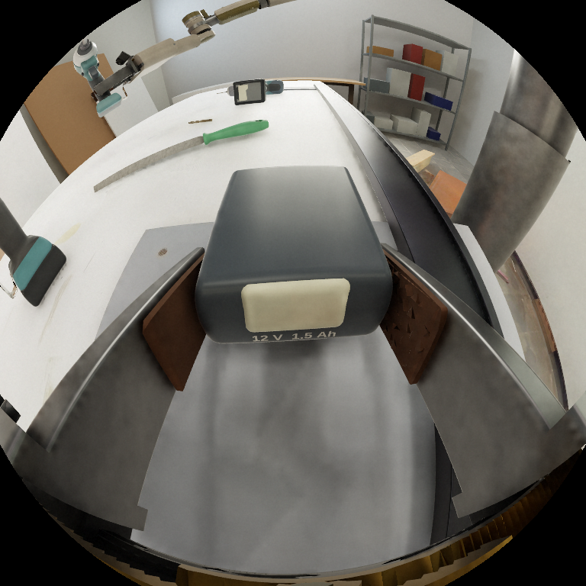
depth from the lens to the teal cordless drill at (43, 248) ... 12.4 cm
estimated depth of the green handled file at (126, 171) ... 25.2 cm
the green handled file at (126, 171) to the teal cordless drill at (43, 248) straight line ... 19.5 cm
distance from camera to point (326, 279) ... 6.0 cm
